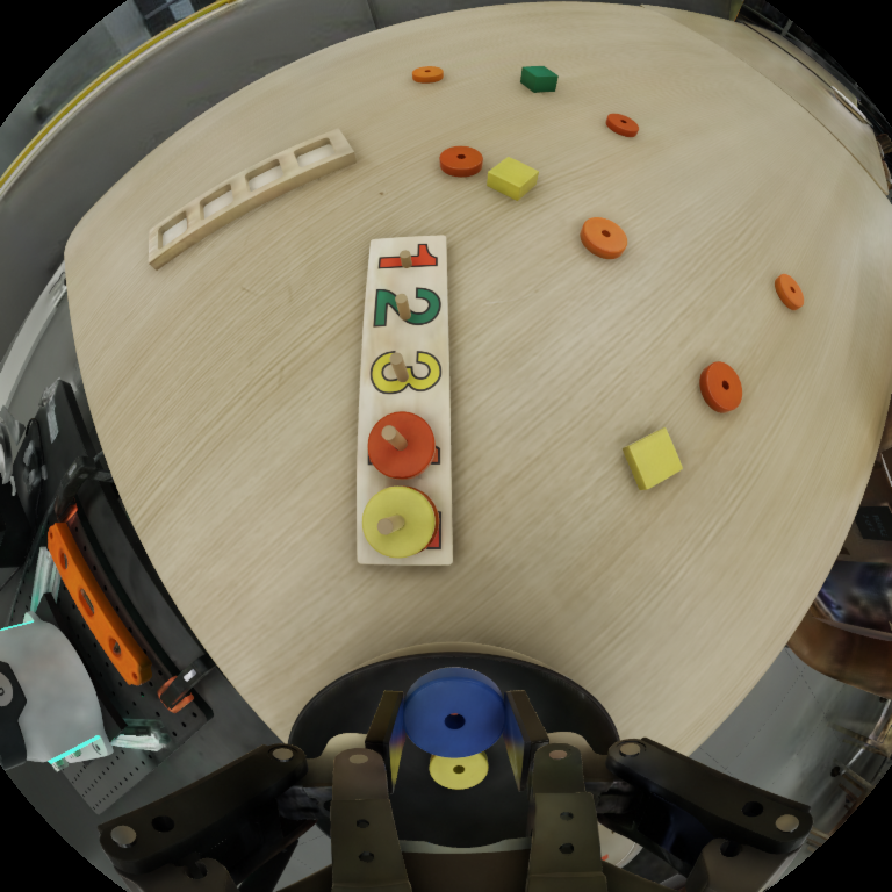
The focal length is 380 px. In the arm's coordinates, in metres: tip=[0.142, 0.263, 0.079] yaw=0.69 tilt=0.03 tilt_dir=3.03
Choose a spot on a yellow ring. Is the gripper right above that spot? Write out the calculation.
Yellow ring: pixel (418, 531)
Going straight down, the gripper lands at: (454, 648)
Offset right in the image ≈ -0.018 m
Offset up in the image ≈ 0.066 m
Image right, in the arm's axes = (cos(yaw), sin(yaw)) = (cos(0.69), sin(0.69)) = (0.771, 0.637)
Image up, in the arm's axes = (-sin(yaw), cos(yaw)) = (-0.637, 0.771)
Move = offset right × image right + offset up × image up = -0.018 × (0.771, 0.637) + 0.066 × (-0.637, 0.771) = (-0.056, 0.039) m
Target = tip + move = (0.142, 0.263) + (-0.056, 0.039) = (0.086, 0.302) m
Length of the move = √((-0.056)² + 0.039²) = 0.068 m
Lined up (within 0.02 m)? 0.068 ≥ 0.02, so no
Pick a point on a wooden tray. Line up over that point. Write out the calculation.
Wooden tray: pixel (243, 195)
Going straight down, the gripper lands at: (454, 648)
Offset right in the image ≈ -0.186 m
Offset up in the image ≈ 0.336 m
Image right, in the arm's axes = (cos(yaw), sin(yaw)) = (cos(0.69), sin(0.69)) = (0.771, 0.637)
Image up, in the arm's axes = (-sin(yaw), cos(yaw)) = (-0.637, 0.771)
Move = offset right × image right + offset up × image up = -0.186 × (0.771, 0.637) + 0.336 × (-0.637, 0.771) = (-0.357, 0.141) m
Target = tip + move = (0.142, 0.263) + (-0.357, 0.141) = (-0.215, 0.404) m
Length of the move = √((-0.357)² + 0.141²) = 0.384 m
Lined up already (within 0.02 m)? 0.384 ≥ 0.02, so no
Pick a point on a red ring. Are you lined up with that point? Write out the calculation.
Red ring: pixel (418, 445)
Going straight down, the gripper lands at: (454, 648)
Offset right in the image ≈ -0.020 m
Offset up in the image ≈ 0.110 m
Image right, in the arm's axes = (cos(yaw), sin(yaw)) = (cos(0.69), sin(0.69)) = (0.771, 0.637)
Image up, in the arm's axes = (-sin(yaw), cos(yaw)) = (-0.637, 0.771)
Move = offset right × image right + offset up × image up = -0.020 × (0.771, 0.637) + 0.110 × (-0.637, 0.771) = (-0.085, 0.072) m
Target = tip + move = (0.142, 0.263) + (-0.085, 0.072) = (0.057, 0.335) m
Length of the move = √((-0.085)² + 0.072²) = 0.111 m
Lined up (within 0.02 m)? 0.111 ≥ 0.02, so no
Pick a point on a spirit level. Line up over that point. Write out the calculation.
Spirit level: pixel (59, 546)
Going straight down, the gripper lands at: (454, 648)
Offset right in the image ≈ -0.412 m
Offset up in the image ≈ 0.010 m
Image right, in the arm's axes = (cos(yaw), sin(yaw)) = (cos(0.69), sin(0.69)) = (0.771, 0.637)
Image up, in the arm's axes = (-sin(yaw), cos(yaw)) = (-0.637, 0.771)
Move = offset right × image right + offset up × image up = -0.412 × (0.771, 0.637) + 0.010 × (-0.637, 0.771) = (-0.324, -0.255) m
Target = tip + move = (0.142, 0.263) + (-0.324, -0.255) = (-0.182, 0.008) m
Length of the move = √((-0.324)² + (-0.255)²) = 0.412 m
Lined up already (within 0.02 m)? 0.412 ≥ 0.02, so no
